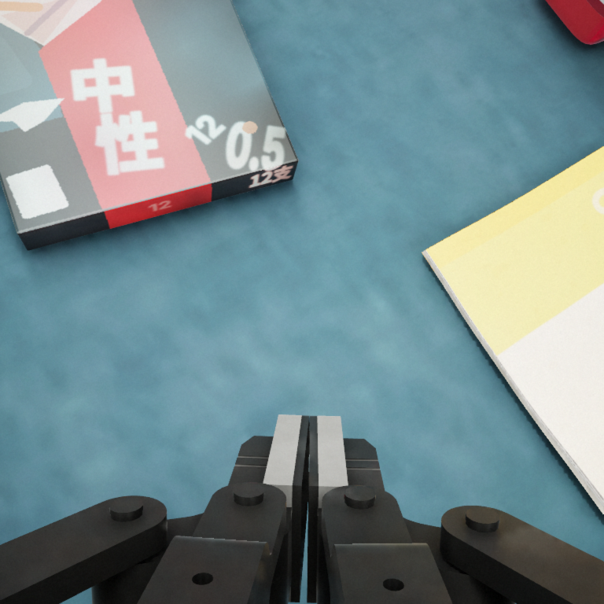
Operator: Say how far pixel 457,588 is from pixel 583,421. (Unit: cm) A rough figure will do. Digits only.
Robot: 18
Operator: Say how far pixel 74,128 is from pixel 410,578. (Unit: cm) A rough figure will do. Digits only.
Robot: 22
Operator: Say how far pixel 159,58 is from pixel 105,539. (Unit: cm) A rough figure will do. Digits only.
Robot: 21
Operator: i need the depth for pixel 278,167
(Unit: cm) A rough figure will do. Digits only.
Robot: 26
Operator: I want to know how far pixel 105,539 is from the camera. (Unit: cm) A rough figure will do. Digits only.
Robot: 10
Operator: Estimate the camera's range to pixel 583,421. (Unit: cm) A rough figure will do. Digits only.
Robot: 26
